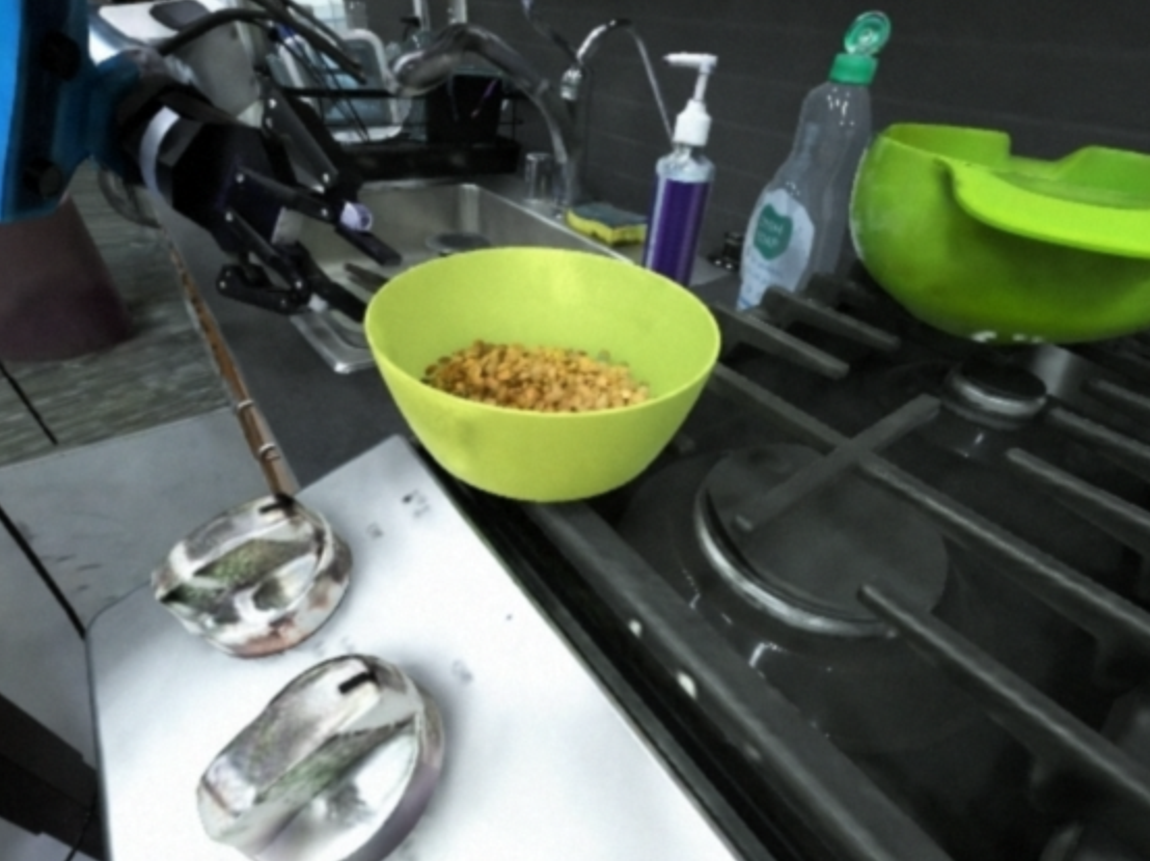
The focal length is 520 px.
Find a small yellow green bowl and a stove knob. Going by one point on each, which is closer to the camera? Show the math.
Small yellow green bowl: pixel (540, 279), depth ≈ 22.7 cm
Stove knob: pixel (360, 770), depth ≈ 12.6 cm
Comparison: 12.6 < 22.7
Closer: stove knob
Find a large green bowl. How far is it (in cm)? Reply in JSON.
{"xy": [1126, 237], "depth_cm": 18.7}
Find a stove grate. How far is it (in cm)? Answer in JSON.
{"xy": [1126, 803], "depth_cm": 12.2}
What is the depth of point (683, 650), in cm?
13.8
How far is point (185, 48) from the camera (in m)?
0.33
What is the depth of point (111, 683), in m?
0.17
